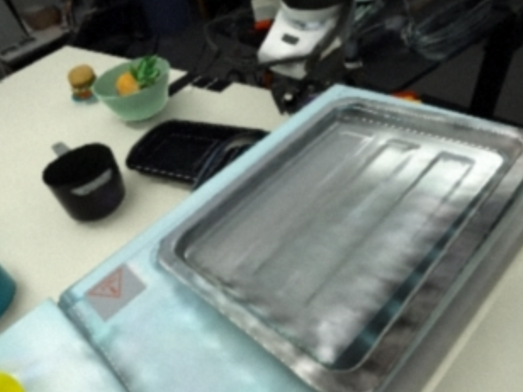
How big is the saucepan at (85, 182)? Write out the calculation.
Actual span ≈ 12.5 cm
Opposite edges: (44, 182), (125, 182)
Span in pixels = 125 - 44 = 81 px
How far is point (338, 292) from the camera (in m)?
0.215
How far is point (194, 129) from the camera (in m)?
0.717
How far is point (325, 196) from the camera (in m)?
0.275
